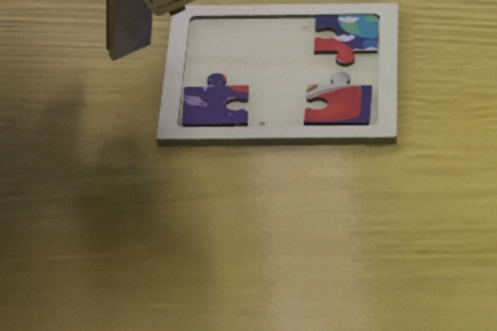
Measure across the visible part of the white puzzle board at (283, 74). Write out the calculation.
True size ≈ 11.0 cm
Opposite edges: (163, 76), (396, 73)
Size in the image = sqrt((396 - 163)^2 + (76 - 73)^2) = 233 px
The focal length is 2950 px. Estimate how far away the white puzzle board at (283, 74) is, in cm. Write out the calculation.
Depth = focal length * true size / size in the image = 2950 * 11.0 / 233 = 139.3 cm
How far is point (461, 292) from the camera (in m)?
1.259
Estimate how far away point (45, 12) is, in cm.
144.6
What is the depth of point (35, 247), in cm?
129.3
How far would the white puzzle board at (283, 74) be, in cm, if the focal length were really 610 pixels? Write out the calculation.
Depth = focal length * true size / size in the image = 610 * 11.0 / 233 = 28.8 cm
